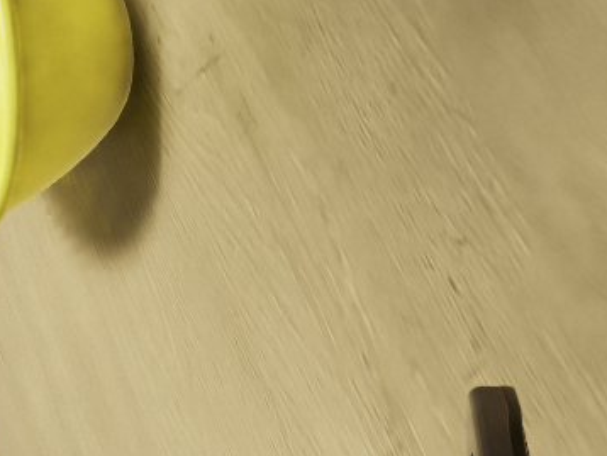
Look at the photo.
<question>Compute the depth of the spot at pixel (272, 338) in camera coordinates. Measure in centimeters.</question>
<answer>I'd say 43 centimeters.</answer>
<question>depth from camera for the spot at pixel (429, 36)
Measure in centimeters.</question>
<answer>Roughly 32 centimeters from the viewpoint.</answer>
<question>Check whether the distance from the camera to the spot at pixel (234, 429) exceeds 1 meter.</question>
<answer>No.</answer>
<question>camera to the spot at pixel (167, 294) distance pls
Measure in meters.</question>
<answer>It's roughly 0.50 meters from the lens.</answer>
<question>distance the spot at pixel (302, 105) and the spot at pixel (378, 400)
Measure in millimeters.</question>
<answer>Straight line: 112 millimeters.</answer>
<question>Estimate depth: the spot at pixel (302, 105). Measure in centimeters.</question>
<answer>Roughly 39 centimeters from the viewpoint.</answer>
